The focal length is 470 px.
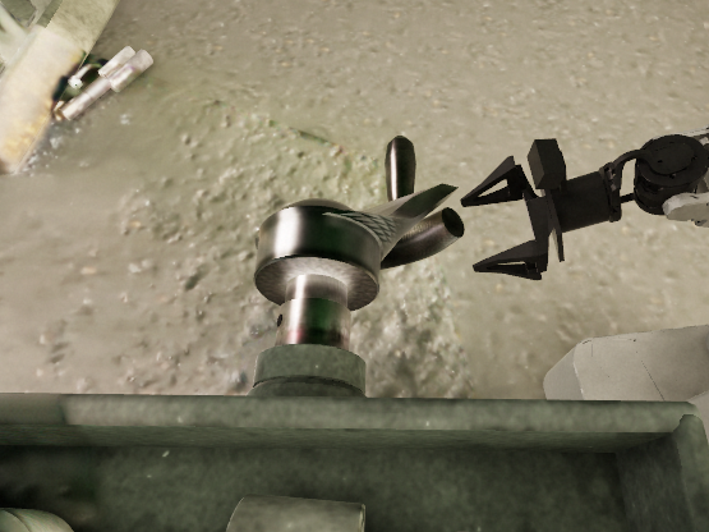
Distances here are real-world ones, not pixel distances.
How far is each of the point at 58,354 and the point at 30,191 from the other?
0.560 m

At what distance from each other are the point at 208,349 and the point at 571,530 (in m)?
1.166

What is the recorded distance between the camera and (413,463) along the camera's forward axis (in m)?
0.144

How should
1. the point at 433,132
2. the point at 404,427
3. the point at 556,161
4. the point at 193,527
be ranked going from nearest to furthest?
the point at 404,427
the point at 193,527
the point at 556,161
the point at 433,132

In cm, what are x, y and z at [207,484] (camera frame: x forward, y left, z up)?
(14.5, 4.6, -7.0)

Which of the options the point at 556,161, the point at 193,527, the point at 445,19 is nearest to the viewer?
the point at 193,527

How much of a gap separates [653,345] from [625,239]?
1.633 ft

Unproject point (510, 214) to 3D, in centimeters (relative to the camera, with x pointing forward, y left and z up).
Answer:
(136.5, -45.7, 14.2)

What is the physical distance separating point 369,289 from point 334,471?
0.098m

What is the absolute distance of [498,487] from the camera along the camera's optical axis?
0.454 feet

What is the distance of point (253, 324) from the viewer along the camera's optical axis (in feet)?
4.048

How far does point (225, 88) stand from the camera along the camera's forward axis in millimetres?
1683

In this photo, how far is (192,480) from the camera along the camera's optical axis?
14.6 cm

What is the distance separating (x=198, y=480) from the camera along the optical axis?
146 millimetres

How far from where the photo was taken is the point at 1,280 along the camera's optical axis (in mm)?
1346

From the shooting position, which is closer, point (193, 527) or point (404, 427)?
point (404, 427)

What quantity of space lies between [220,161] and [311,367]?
143.7 centimetres

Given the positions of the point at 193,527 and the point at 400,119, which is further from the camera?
the point at 400,119

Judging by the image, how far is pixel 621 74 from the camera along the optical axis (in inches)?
64.16

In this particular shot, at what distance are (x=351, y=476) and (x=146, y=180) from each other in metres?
1.519

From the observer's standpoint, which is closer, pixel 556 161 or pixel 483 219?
pixel 556 161

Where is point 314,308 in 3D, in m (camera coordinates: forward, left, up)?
(0.204, 0.016, -0.020)

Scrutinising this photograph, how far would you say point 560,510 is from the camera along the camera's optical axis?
13.4cm
